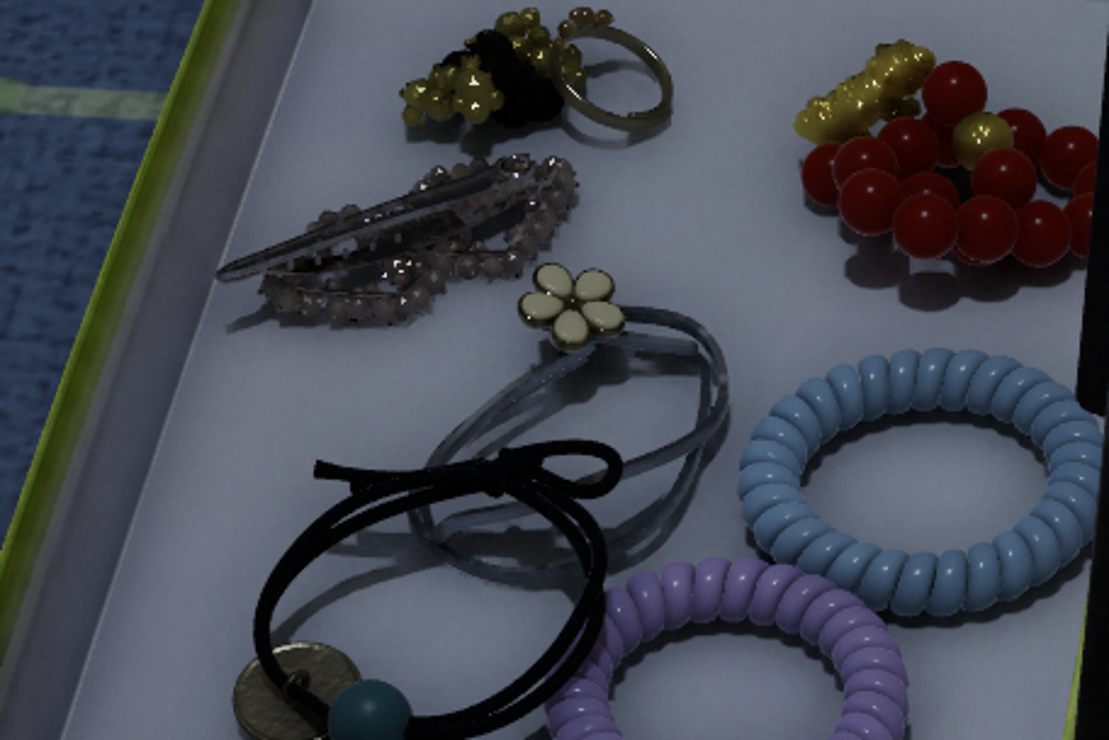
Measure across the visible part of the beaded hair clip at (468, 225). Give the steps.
True size ≈ 5.5 cm
Edge pixels: (267, 298), (578, 186)
Size in pixels = √((578 − 267)² + (298 − 186)²) = 331 px
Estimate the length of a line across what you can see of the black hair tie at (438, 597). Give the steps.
True size ≈ 5.2 cm
Edge pixels: (267, 577), (605, 617)
Size in pixels = √((605 − 267)² + (617 − 577)²) = 340 px
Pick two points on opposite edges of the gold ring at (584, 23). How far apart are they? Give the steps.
True size ≈ 2.3 cm
Edge pixels: (559, 25), (660, 126)
Size in pixels = √((660 − 559)² + (126 − 25)²) = 143 px
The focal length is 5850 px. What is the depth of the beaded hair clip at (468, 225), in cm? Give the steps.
Distance = focal length × true size / size in pixels = 5850 × 5.5 / 331 = 97.2 cm
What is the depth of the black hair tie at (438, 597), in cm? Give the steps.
Distance = focal length × true size / size in pixels = 5850 × 5.2 / 340 = 89.5 cm
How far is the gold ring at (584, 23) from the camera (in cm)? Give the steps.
Distance = focal length × true size / size in pixels = 5850 × 2.3 / 143 = 94.1 cm
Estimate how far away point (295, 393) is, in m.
0.91
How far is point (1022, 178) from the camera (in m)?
0.91
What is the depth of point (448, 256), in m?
0.93
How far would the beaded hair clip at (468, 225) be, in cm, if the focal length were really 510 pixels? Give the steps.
Distance = focal length × true size / size in pixels = 510 × 5.5 / 331 = 8.5 cm
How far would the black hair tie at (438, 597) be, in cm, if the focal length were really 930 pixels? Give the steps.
Distance = focal length × true size / size in pixels = 930 × 5.2 / 340 = 14.2 cm
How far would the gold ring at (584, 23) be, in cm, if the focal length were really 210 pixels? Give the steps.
Distance = focal length × true size / size in pixels = 210 × 2.3 / 143 = 3.4 cm
